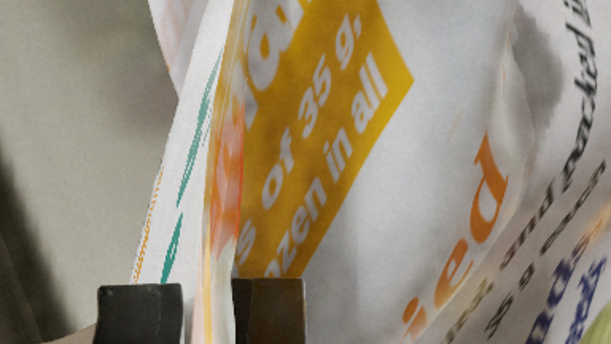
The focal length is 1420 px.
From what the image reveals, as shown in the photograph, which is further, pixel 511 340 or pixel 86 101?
pixel 86 101

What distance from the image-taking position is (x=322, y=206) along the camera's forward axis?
0.459 ft

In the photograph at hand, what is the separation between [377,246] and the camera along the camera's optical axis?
150mm

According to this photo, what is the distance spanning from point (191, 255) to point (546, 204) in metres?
0.09

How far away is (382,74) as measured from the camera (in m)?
0.15

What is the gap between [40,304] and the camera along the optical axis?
72.5cm

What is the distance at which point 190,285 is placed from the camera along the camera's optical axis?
0.13m

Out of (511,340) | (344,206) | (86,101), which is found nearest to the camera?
(344,206)

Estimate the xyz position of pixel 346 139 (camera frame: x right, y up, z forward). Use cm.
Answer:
(0.4, 0.3, 14.2)

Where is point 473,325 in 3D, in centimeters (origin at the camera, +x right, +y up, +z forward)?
(2.5, -2.3, 21.0)

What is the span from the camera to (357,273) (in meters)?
0.15

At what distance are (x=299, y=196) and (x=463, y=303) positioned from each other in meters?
0.07

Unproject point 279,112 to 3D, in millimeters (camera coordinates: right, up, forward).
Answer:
(-2, 5, 124)

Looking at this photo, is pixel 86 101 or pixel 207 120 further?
pixel 86 101

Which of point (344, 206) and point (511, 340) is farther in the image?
point (511, 340)

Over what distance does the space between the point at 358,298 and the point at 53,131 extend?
0.66 meters

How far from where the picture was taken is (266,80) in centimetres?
12.1

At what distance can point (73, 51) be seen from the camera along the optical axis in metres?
0.82

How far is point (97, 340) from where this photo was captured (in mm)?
109

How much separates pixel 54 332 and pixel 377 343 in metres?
0.58

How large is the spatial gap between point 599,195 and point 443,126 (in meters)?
0.07

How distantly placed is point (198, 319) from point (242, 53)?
26mm

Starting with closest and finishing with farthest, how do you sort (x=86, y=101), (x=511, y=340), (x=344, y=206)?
(x=344, y=206)
(x=511, y=340)
(x=86, y=101)
